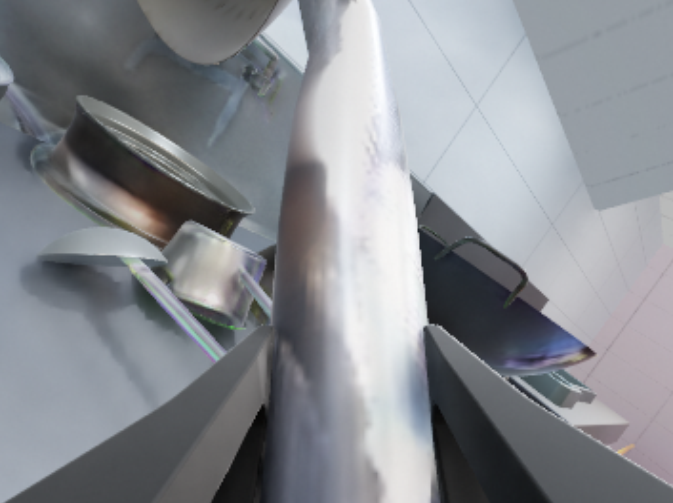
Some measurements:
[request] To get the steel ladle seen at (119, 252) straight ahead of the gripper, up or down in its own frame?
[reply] You'd move down.
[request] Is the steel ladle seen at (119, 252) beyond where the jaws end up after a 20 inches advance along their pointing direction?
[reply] No.
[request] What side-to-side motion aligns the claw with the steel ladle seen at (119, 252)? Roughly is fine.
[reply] 9 inches left, roughly.
